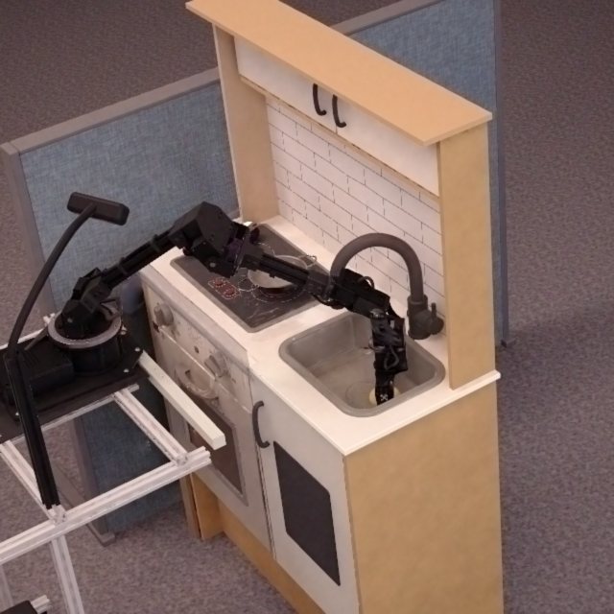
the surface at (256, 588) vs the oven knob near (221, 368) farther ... the surface at (256, 588)
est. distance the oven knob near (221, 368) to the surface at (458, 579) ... 0.51 meters
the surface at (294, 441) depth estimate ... 2.25 meters
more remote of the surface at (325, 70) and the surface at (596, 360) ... the surface at (596, 360)
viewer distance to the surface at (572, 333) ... 3.33 meters
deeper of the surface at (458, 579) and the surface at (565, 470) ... the surface at (565, 470)
